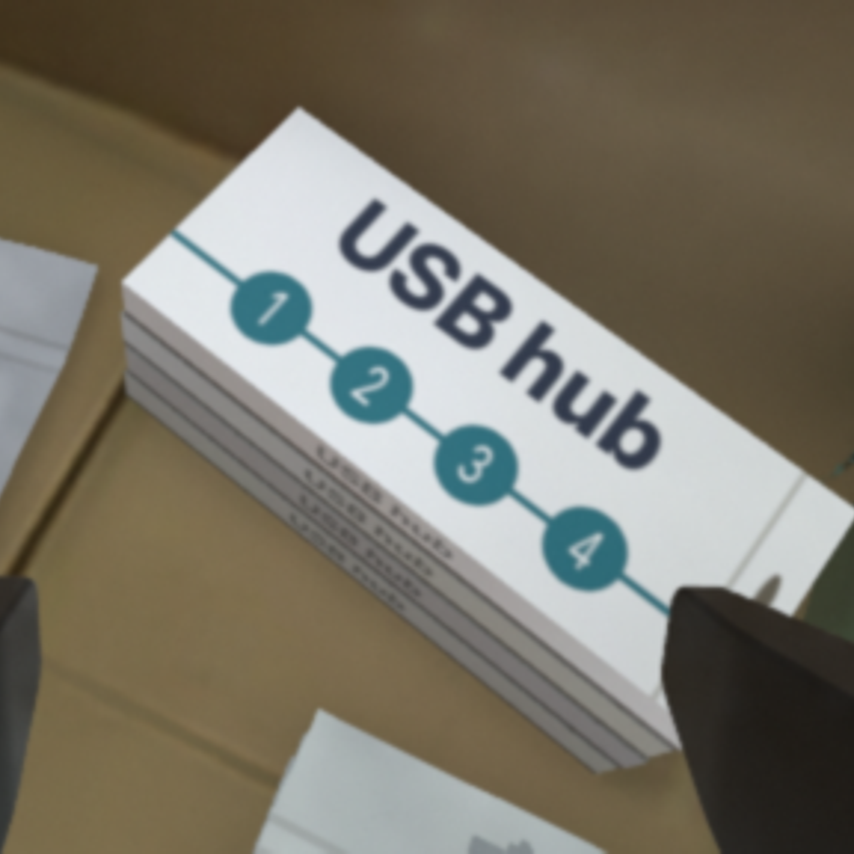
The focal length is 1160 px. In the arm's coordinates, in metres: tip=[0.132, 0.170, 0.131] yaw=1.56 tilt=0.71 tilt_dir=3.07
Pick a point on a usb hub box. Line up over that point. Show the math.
Usb hub box: pixel (588, 698)
Spot straight below the gripper: (244, 791)
Gap right in the picture ≈ 0.079 m
Gap up in the picture ≈ 0.020 m
Picture right, in the arm's axes = (cos(yaw), sin(yaw)) = (cos(1.56), sin(1.56)) = (0.011, 1.000)
Picture up, in the arm's axes = (-sin(yaw), cos(yaw)) = (-1.000, 0.011)
Move = gap right × picture right + gap up × picture up = 0.079 × (0.011, 1.000) + 0.020 × (-1.000, 0.011) = (-0.019, 0.079) m
New position = tip + move = (0.132, 0.170) + (-0.019, 0.079) = (0.113, 0.249) m
Length of the move = √((-0.019)² + 0.079²) = 0.081 m
Lined up to begin with (within 0.02 m)? 0.081 ≥ 0.02, so no
